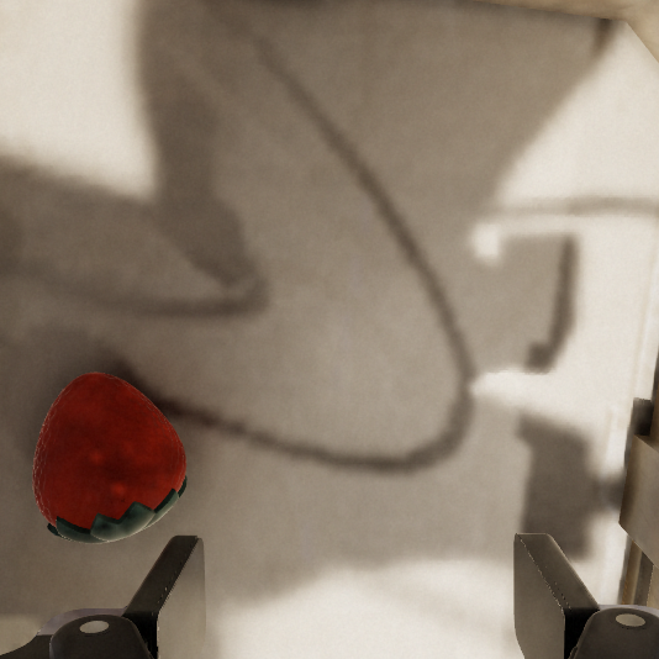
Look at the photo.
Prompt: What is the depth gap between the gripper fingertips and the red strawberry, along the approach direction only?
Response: 61 mm.

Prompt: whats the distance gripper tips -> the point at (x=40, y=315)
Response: 149 mm.

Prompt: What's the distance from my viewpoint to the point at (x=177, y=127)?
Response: 251 mm.

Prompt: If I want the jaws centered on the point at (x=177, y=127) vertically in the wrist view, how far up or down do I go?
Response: Up: 107 mm.

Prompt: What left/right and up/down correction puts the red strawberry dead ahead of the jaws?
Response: Left: 62 mm and up: 6 mm.

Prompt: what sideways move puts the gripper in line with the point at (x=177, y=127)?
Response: Left: 58 mm.

